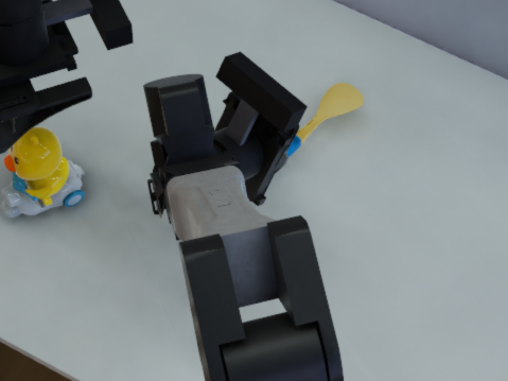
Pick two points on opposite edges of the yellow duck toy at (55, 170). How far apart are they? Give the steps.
Actual span ≈ 7.7 cm
Opposite edges: (12, 172), (81, 169)
Span in pixels = √((81 - 12)² + (172 - 169)²) = 69 px
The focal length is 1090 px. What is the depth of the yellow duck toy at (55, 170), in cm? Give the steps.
Depth = focal length × actual span / span in pixels = 1090 × 7.7 / 69 = 121.6 cm
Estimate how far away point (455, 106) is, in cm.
130.7
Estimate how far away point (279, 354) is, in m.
0.734
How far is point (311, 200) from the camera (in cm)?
122.3
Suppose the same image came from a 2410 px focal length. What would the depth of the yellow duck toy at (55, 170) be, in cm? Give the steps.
Depth = focal length × actual span / span in pixels = 2410 × 7.7 / 69 = 268.9 cm
